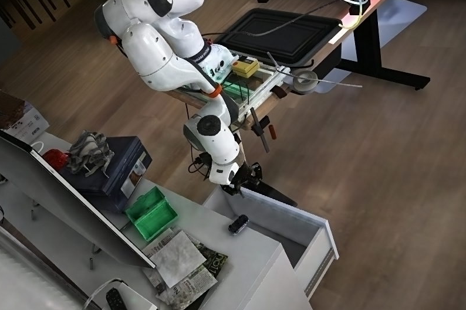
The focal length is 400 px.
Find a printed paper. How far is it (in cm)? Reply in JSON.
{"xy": [165, 239], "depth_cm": 130.1}
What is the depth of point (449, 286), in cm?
142.8
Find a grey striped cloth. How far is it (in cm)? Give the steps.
Location: (89, 139)
Opposite edges: (85, 176), (94, 131)
Apparent span = √((94 − 85)² + (176 − 131)²) = 46 px
Actual span ≈ 18.6 cm
Depth = focal length × actual span / apparent span = 400 × 18.6 / 46 = 161.7 cm
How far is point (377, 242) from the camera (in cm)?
163.5
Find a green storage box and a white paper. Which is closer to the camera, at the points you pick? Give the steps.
Green storage box: at (147, 217), depth ≈ 136.3 cm
White paper: at (189, 258), depth ≈ 119.3 cm
Depths: 119.3 < 136.3
Answer: white paper
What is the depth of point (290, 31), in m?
1.602
